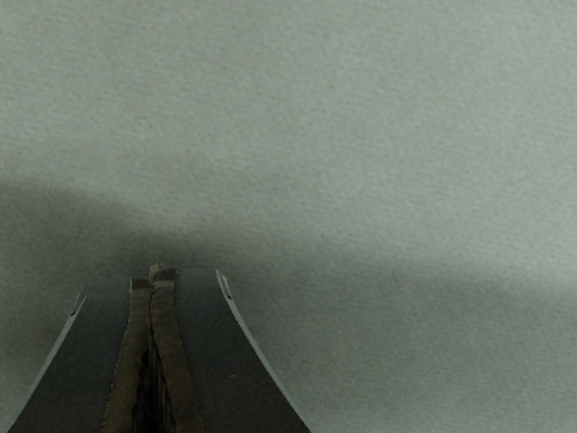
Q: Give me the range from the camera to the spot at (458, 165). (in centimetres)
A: Roughly 10 centimetres.
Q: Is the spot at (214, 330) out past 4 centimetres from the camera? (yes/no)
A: yes
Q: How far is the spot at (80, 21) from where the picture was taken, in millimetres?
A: I'd estimate 89 millimetres.
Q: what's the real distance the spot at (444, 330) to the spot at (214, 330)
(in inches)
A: About 2 inches.
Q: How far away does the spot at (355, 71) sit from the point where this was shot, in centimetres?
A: 10 centimetres.
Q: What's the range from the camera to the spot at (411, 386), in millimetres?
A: Looks like 119 millimetres.
